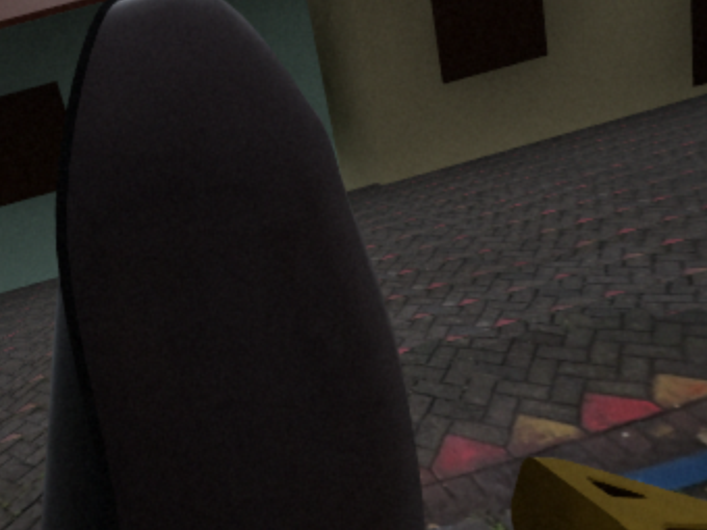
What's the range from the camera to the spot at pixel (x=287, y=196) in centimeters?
approximately 7.9 centimeters
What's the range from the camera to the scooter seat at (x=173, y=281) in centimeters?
approximately 6.9 centimeters
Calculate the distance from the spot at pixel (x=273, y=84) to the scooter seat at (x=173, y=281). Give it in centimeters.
approximately 3.7 centimeters
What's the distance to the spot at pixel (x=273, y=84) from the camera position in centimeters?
approximately 8.5 centimeters
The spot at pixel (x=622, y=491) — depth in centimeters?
approximately 9.0 centimeters
